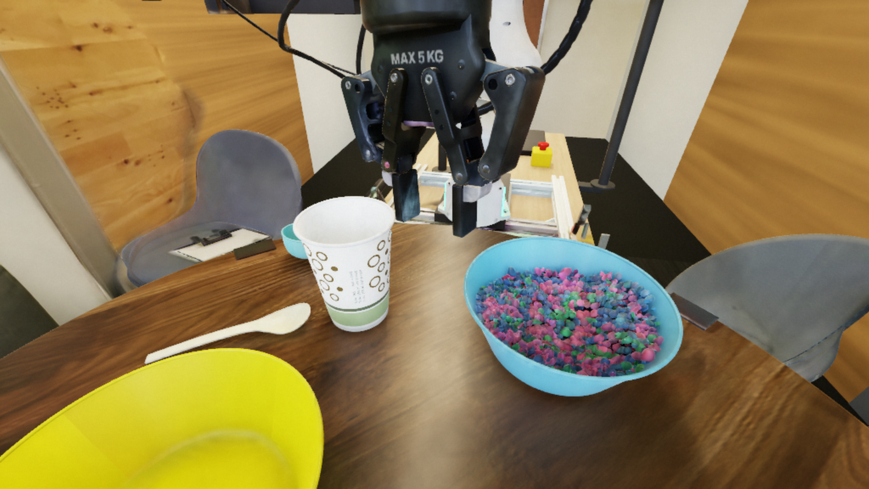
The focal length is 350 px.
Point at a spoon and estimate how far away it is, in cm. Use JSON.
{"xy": [294, 319], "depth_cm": 35.5}
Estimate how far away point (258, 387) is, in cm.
24.8
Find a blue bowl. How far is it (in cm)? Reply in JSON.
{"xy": [496, 267], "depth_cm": 35.8}
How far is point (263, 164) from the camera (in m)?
1.652
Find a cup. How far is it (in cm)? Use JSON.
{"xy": [347, 256], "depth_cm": 28.2}
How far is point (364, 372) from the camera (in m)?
0.307
